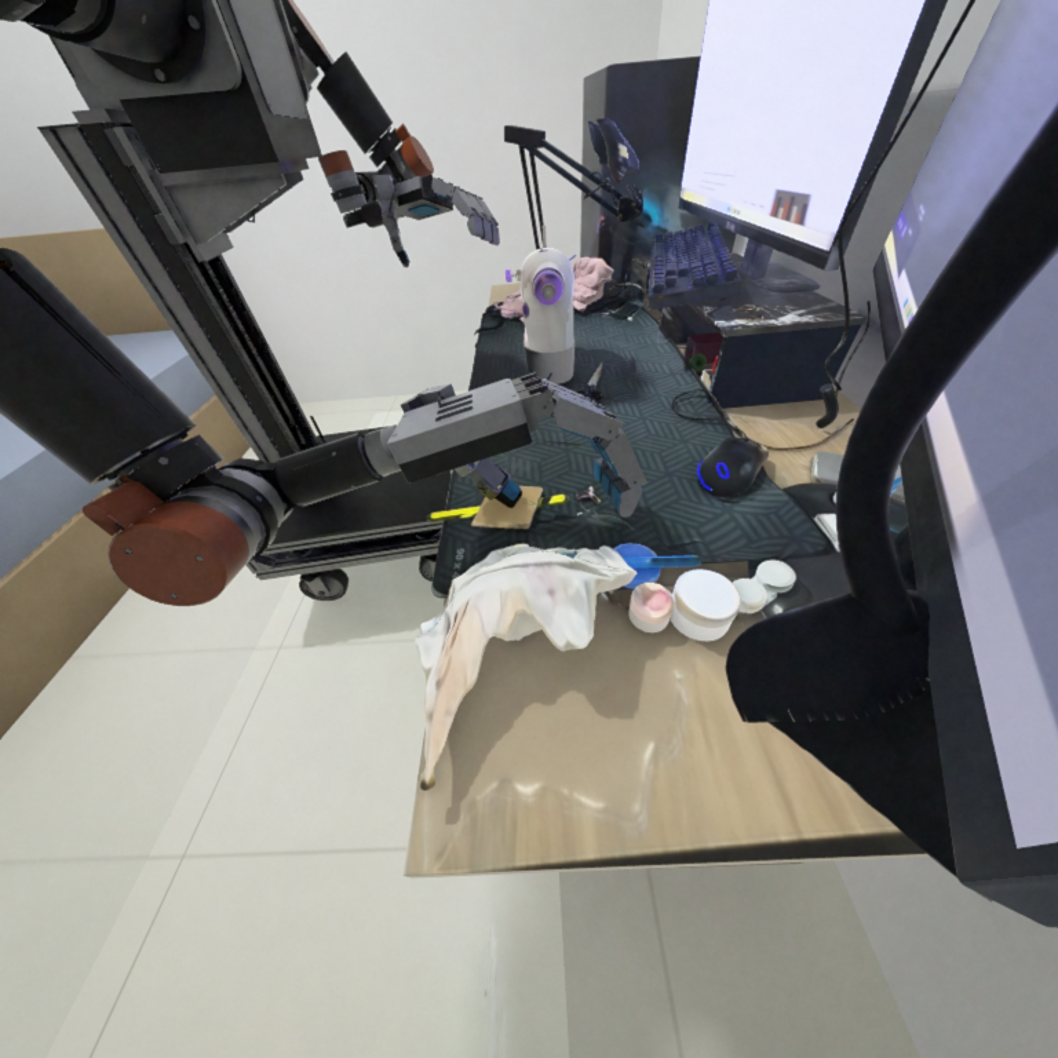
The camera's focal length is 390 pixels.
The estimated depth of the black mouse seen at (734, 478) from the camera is 0.459 m.
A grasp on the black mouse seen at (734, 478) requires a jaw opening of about 0.058 m.
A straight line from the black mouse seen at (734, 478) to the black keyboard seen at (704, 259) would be 0.429 m long.
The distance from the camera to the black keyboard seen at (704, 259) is 0.647 m.
